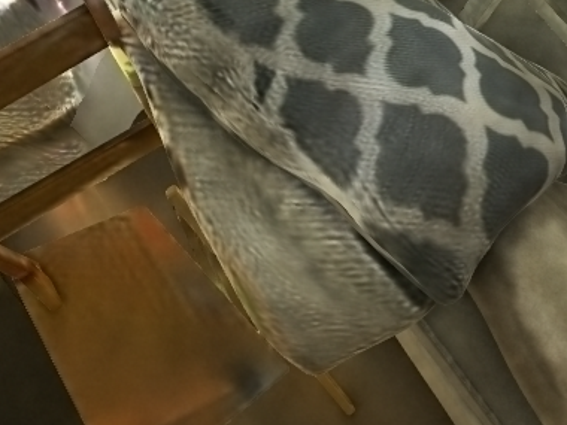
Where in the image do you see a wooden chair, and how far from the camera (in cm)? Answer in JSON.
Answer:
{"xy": [88, 293], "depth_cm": 75.9}

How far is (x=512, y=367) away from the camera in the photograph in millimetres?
414

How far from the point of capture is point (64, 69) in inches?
20.55

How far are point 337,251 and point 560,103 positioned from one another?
26.1 centimetres

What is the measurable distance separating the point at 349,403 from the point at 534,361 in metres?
0.608

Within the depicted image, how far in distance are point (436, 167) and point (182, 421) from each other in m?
0.479

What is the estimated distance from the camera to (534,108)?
16.89 inches

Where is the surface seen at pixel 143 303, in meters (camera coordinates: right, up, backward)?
(-0.173, -0.112, -0.747)

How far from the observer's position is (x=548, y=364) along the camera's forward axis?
1.275 feet

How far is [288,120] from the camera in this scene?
425 millimetres

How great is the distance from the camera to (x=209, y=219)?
1.478 ft

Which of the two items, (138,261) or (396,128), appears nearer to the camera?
(396,128)

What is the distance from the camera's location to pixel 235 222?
44.4 centimetres

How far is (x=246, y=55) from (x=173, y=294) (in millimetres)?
405

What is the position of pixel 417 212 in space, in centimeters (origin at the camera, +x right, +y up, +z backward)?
(10.3, 0.0, -39.1)

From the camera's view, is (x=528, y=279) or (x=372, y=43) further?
(x=372, y=43)

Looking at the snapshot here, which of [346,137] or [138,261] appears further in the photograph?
[138,261]

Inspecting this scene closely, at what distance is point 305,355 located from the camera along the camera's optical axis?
17.16 inches
